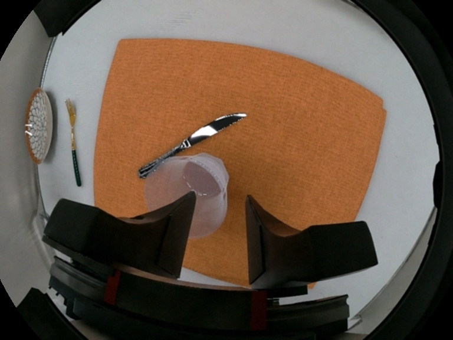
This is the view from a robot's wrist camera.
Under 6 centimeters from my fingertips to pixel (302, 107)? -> no
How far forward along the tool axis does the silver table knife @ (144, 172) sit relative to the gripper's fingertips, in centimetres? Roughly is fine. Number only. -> 7
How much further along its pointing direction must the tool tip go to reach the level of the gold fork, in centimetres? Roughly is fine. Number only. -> 7
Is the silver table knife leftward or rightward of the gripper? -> left
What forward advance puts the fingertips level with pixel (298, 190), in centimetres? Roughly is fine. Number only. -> 5
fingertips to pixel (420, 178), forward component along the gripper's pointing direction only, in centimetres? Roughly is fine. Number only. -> 5
